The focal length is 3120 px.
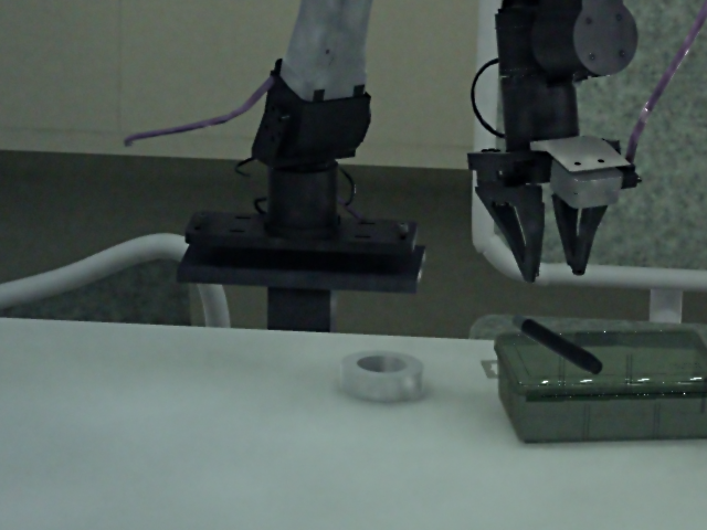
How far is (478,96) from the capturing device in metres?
3.467

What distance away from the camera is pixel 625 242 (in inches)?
138.10

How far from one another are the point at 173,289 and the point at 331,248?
0.398m

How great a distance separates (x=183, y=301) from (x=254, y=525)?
88.8cm

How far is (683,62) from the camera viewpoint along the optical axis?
345.3 cm

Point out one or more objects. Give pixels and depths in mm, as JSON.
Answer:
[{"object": "black pen", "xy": [545, 334], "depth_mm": 2401}]

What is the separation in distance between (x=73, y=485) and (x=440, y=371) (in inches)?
14.83

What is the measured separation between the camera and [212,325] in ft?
10.120

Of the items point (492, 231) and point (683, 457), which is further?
point (492, 231)

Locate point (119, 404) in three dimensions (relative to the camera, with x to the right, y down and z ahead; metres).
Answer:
(-0.182, 0.109, 2.435)

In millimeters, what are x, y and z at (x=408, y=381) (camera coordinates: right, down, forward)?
(43, 91, 2447)

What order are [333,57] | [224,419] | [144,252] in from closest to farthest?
[224,419]
[333,57]
[144,252]

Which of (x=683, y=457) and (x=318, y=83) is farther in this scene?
(x=318, y=83)

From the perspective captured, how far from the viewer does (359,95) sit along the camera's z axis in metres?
2.664

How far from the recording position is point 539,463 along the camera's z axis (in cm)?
233.0

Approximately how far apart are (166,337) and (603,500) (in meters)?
0.484

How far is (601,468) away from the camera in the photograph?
232.1 cm

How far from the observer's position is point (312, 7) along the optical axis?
103.16 inches
